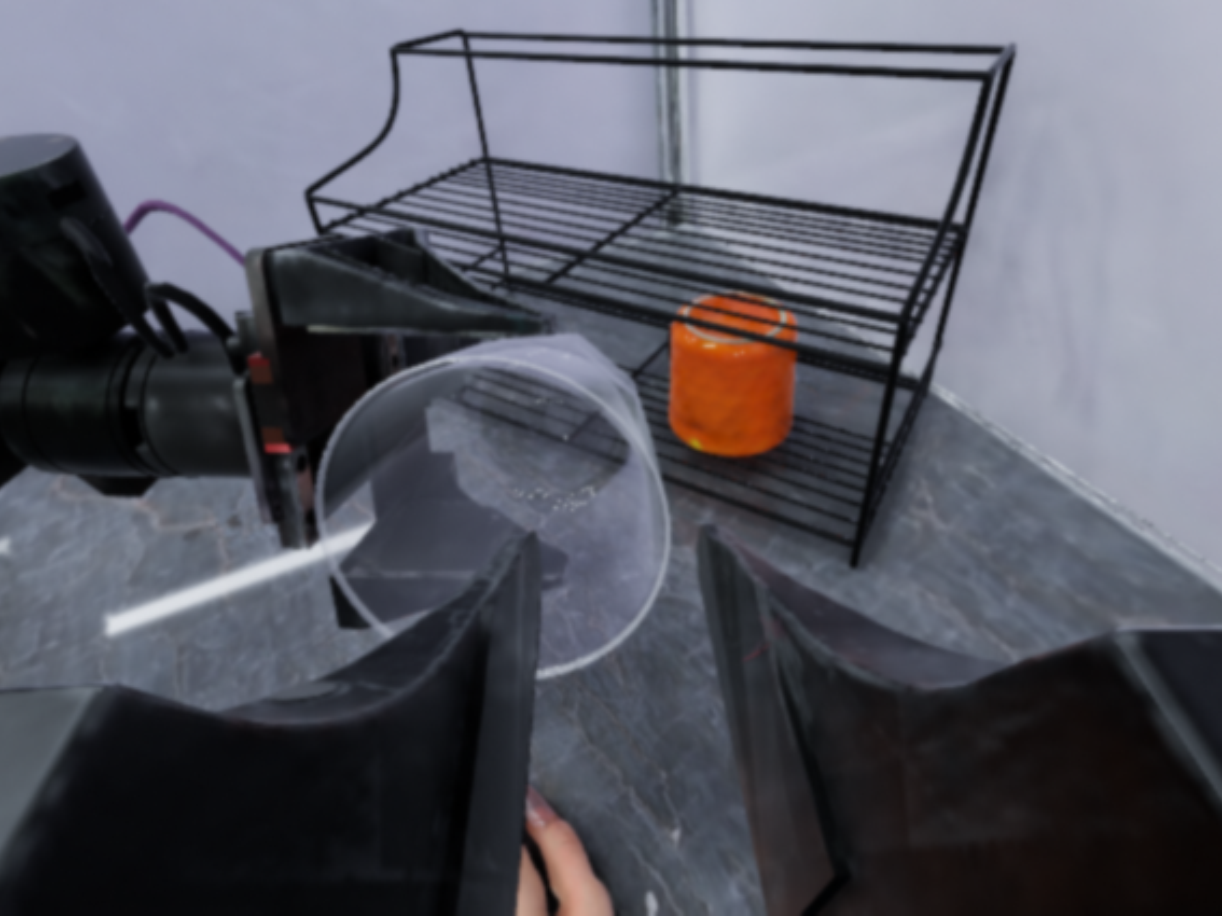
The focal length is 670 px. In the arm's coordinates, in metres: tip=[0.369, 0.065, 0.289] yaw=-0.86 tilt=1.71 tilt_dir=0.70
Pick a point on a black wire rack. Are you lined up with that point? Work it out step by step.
Black wire rack: at (880, 477)
Spot straight below the gripper: (653, 901)
Gap right in the picture ≈ 0.149 m
Gap up in the picture ≈ 0.178 m
Picture right, in the arm's axes = (cos(yaw), sin(yaw)) = (cos(-0.86), sin(-0.86)) = (0.652, -0.758)
Picture up, in the arm's axes = (-sin(yaw), cos(yaw)) = (0.758, 0.652)
Move = gap right × picture right + gap up × picture up = 0.149 × (0.652, -0.758) + 0.178 × (0.758, 0.652) = (0.232, 0.003) m
Goal = tip + move = (0.369, 0.065) + (0.232, 0.003) = (0.601, 0.068) m
Length of the move = √(0.232² + 0.003²) = 0.232 m
Lined up (within 0.02 m)? 0.232 ≥ 0.02, so no
